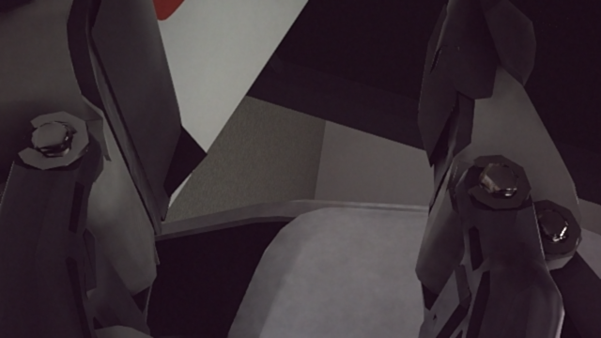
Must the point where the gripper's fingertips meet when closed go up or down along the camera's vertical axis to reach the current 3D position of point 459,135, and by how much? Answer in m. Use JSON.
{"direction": "down", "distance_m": 0.029}

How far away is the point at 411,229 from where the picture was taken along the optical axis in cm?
28.7

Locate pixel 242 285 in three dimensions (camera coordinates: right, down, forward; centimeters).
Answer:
(-4.5, 9.0, 46.9)

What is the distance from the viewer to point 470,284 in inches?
2.98

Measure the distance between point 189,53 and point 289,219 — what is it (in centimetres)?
17.2

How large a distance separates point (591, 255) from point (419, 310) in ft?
0.27

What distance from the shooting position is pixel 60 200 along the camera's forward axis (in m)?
0.07

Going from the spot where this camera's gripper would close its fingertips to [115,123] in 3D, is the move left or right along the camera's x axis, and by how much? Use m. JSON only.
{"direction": "left", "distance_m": 0.029}

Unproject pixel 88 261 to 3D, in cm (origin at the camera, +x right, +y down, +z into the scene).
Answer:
(-2.5, 1.1, 7.3)

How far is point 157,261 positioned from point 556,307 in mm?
72

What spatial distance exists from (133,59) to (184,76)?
146 millimetres

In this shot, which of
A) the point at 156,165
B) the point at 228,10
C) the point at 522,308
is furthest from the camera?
the point at 228,10

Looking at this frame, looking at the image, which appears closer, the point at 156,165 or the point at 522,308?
the point at 522,308

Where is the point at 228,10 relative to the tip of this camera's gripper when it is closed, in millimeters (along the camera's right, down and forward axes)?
(-32, -34, 140)

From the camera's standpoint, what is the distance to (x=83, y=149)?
0.250 feet

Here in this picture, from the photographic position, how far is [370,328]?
24.9 cm

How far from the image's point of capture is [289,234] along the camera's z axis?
30.1 cm

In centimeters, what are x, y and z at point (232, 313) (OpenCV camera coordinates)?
(-5.7, 12.1, 50.8)

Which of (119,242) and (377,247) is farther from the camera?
(377,247)

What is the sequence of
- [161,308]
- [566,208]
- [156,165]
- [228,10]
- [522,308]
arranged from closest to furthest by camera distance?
[522,308], [566,208], [156,165], [228,10], [161,308]

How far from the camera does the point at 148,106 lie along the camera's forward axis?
10.8cm

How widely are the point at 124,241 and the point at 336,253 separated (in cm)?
19.0

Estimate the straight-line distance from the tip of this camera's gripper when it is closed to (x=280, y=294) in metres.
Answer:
0.17

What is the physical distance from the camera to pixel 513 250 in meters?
0.07

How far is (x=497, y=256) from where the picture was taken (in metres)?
0.07

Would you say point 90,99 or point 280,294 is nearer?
point 90,99

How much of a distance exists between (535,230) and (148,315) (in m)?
0.54
